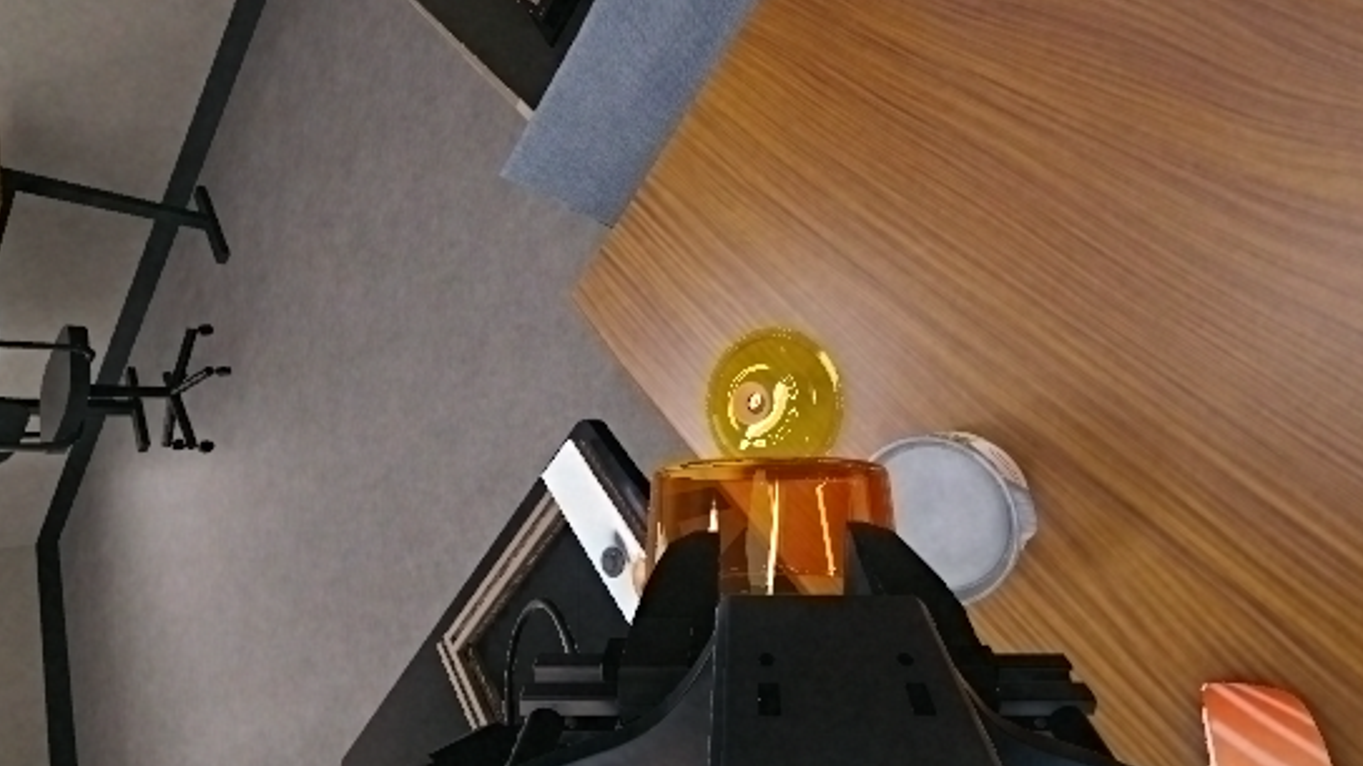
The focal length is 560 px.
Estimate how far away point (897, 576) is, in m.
0.12
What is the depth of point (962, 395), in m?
0.27
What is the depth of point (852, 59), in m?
0.32
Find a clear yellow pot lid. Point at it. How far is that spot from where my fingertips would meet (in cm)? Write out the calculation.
Where the fingertips would meet: pixel (782, 569), depth ~ 14.5 cm
Clear yellow pot lid: pixel (801, 400), depth ~ 29.9 cm
Ahead = object depth - fingertip depth = 29.9 - 14.5 = 15.4 cm
Right of the fingertips ~ 2.3 cm
Down from the fingertips ~ -2.8 cm
Total distance = sqrt(ahead**2 + right**2 + down**2) = sqrt(15.4**2 + 2.3**2 + (-2.8)**2) = 15.8 cm
